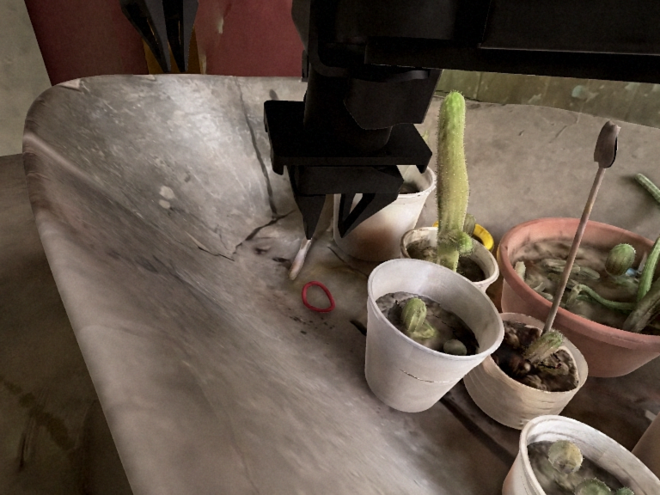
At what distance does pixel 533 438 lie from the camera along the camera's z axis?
0.260m

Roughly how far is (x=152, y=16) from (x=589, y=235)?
554 millimetres

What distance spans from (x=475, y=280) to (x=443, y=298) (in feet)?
0.215

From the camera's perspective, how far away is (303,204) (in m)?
0.239

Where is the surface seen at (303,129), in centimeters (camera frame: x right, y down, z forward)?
(-1.7, -7.4, 22.9)

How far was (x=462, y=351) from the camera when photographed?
0.281m

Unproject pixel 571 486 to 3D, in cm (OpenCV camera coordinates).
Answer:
(16.1, 15.9, 24.2)

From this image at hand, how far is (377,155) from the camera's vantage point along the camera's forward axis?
0.223 meters

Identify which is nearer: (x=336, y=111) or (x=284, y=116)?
(x=336, y=111)

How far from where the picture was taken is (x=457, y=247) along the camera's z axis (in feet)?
1.135

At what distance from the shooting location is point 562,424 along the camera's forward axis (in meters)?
0.262

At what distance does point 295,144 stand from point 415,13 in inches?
4.40

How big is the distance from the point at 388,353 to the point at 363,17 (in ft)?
0.720

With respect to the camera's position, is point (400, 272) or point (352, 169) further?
point (400, 272)

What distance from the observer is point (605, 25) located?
0.093 m

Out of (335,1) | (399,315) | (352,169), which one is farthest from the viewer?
(399,315)

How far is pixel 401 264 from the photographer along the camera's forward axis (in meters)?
0.327

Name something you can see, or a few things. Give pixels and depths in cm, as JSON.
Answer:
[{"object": "thin stick", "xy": [611, 132], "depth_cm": 23.7}, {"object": "small pot", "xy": [536, 352], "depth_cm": 30.6}, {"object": "white pot", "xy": [401, 347], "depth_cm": 25.8}]
